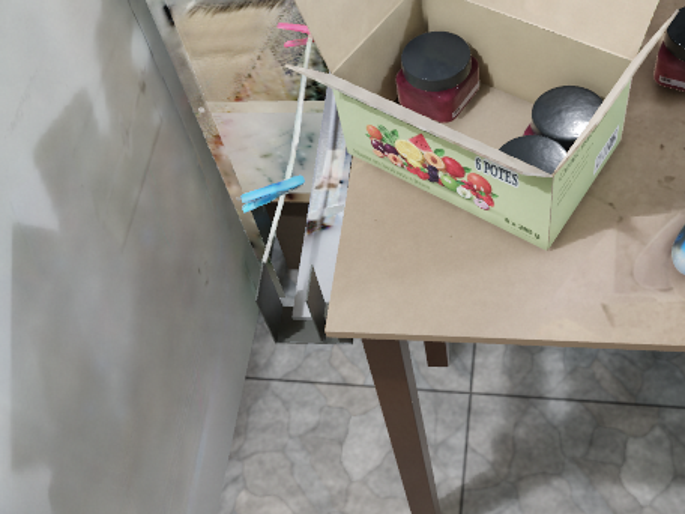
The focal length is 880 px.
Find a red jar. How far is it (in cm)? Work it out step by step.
Position in the image: (442, 108)
Endpoints: (398, 100), (479, 86)
Size in the image = sqrt((479 - 398)**2 + (100 - 86)**2) = 82 px
Real size ~ 10.4 cm
Depth = focal length * real size / size in the image = 880 * 10.4 / 82 = 111.6 cm
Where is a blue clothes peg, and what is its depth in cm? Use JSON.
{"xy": [286, 185], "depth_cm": 102.7}
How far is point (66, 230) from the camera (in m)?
1.219
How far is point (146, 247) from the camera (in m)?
1.480
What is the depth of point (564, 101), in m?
1.012
